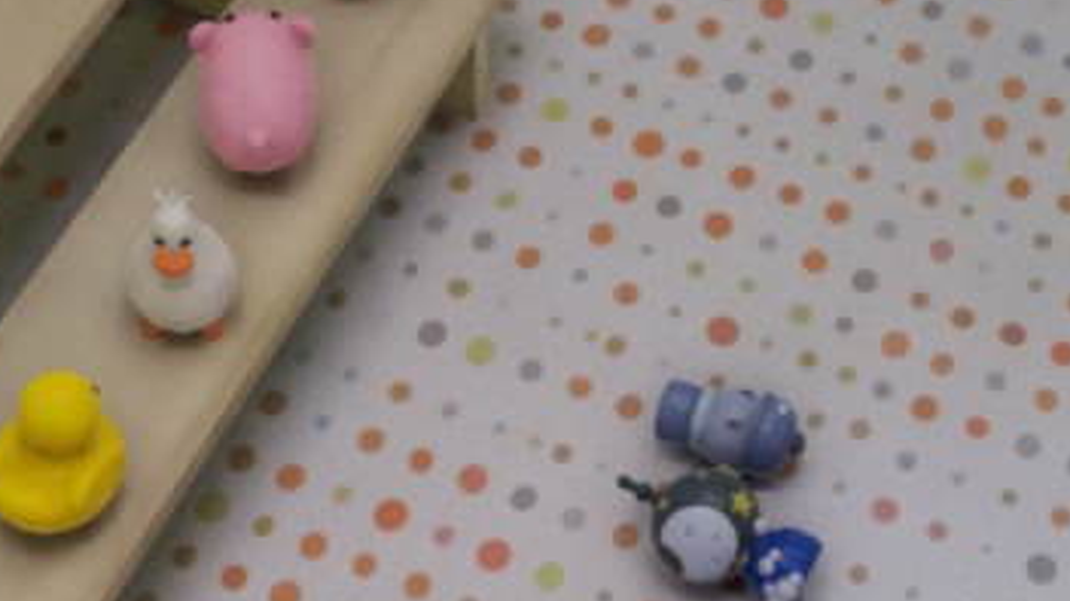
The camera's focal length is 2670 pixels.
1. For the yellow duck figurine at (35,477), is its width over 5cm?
No.
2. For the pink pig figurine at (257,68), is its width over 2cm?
Yes.
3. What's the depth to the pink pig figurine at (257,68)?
71.0cm.
